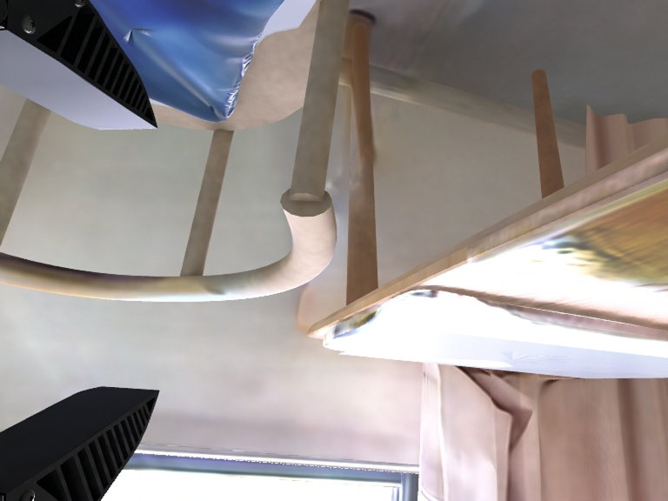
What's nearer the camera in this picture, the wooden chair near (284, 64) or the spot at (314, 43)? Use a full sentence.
Between the wooden chair near (284, 64) and the spot at (314, 43), the one closer to the camera is the spot at (314, 43).
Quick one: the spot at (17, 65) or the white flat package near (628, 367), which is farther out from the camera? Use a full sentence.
Seen from the camera, of the white flat package near (628, 367) and the spot at (17, 65) the further one is the white flat package near (628, 367).
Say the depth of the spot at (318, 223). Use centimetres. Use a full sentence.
Along the camera's viewing axis, the spot at (318, 223) is 37.7 centimeters out.
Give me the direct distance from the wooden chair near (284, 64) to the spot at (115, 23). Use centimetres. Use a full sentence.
Taking depth into account, the wooden chair near (284, 64) and the spot at (115, 23) are 19.2 centimeters apart.
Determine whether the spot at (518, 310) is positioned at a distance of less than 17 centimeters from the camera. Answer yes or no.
no
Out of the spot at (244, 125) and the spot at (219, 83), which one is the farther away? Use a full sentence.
Between the spot at (244, 125) and the spot at (219, 83), the greater distance from the camera belongs to the spot at (244, 125).
